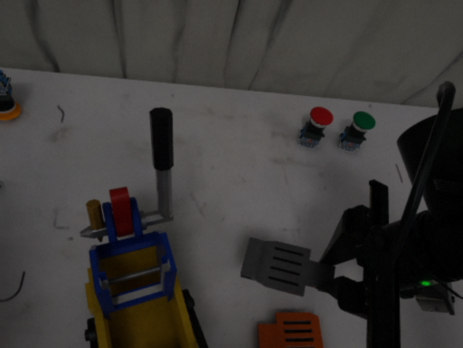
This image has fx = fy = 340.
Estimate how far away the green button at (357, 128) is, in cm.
62.0
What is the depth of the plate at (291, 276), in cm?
39.7
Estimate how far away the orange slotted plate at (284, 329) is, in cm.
42.5
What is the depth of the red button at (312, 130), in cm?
63.3
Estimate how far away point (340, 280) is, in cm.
31.7
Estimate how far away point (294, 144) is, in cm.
64.6
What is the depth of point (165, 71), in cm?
66.9
